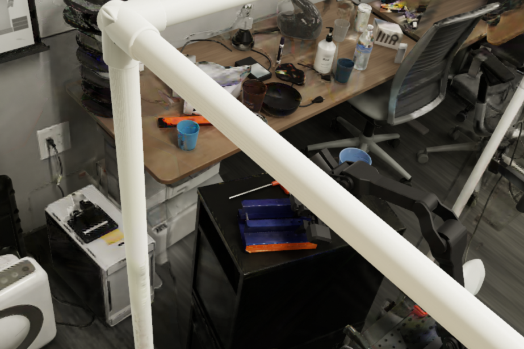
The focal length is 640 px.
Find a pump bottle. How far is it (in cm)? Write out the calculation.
Position in the image: (320, 66)
Opposite edges: (320, 73), (331, 27)
Size in the image = sqrt((331 - 320)^2 + (73 - 27)^2) = 47 px
Real size: about 19.8 cm
Depth = focal length * real size / size in the image = 640 * 19.8 / 47 = 269.6 cm
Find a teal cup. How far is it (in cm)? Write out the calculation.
Position in the image: (342, 70)
Opposite edges: (343, 82), (346, 58)
Size in the image = sqrt((346 - 343)^2 + (82 - 58)^2) = 24 px
Real size: about 10.2 cm
Depth = focal length * real size / size in the image = 640 * 10.2 / 24 = 272.0 cm
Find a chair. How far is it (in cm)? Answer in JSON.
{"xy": [423, 78], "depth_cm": 283.3}
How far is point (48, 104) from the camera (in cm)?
238.8
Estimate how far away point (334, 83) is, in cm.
264.5
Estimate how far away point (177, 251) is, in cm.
282.3
